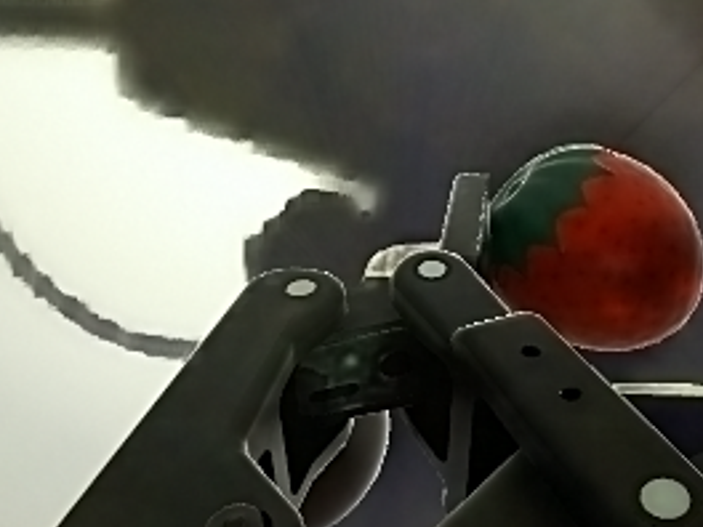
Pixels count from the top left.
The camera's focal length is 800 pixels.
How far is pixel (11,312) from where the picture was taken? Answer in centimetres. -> Around 23.7 cm
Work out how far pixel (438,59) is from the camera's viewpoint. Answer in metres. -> Around 0.170 m
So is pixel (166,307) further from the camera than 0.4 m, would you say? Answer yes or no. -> No
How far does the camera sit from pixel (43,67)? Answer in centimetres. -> Around 19.4 cm
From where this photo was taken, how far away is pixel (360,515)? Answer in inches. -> Around 10.0 in
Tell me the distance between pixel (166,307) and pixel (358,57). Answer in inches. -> Around 3.5 in
